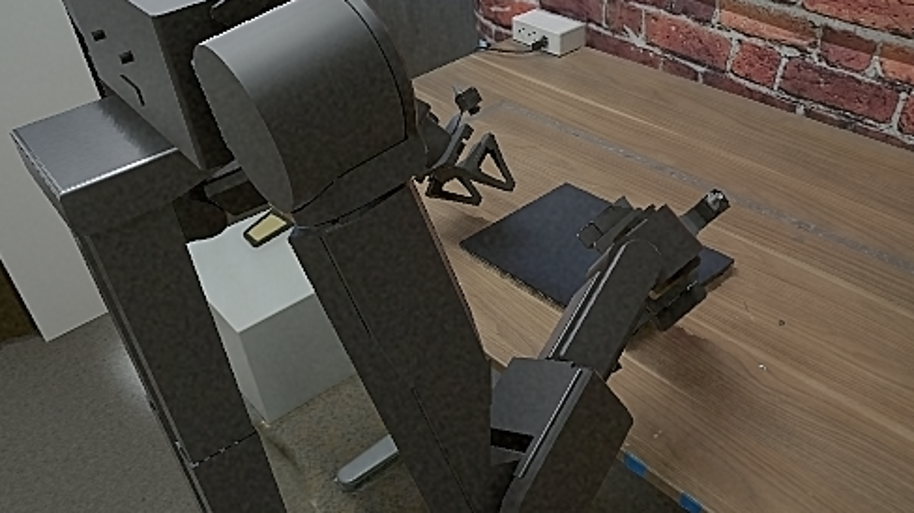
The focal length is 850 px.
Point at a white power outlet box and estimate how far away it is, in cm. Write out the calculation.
Pixel: (538, 27)
Opposite edges: (511, 20), (585, 44)
Apparent size = sqrt((585 - 511)^2 + (44 - 20)^2) = 78 px
Real size ≈ 16.1 cm
Depth = focal length * real size / apparent size = 850 * 16.1 / 78 = 175.4 cm
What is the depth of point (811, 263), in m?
1.086
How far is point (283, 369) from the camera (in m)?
2.156
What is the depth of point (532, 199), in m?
1.272
